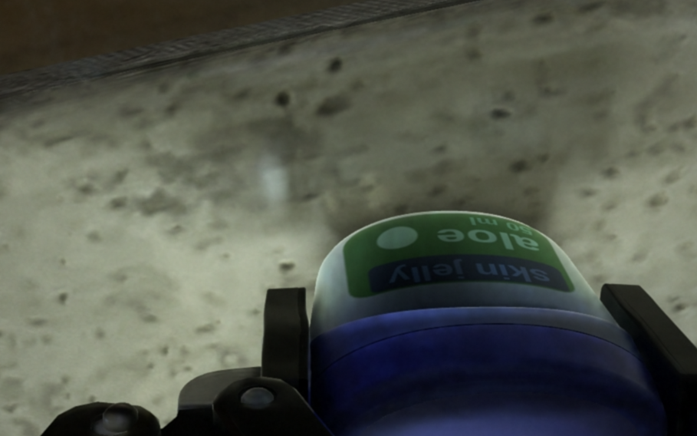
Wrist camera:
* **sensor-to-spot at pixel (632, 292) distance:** 16.3 centimetres
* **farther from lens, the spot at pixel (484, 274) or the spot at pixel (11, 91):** the spot at pixel (11, 91)
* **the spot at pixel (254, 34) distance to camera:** 19.3 centimetres
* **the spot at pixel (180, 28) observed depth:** 33.0 centimetres
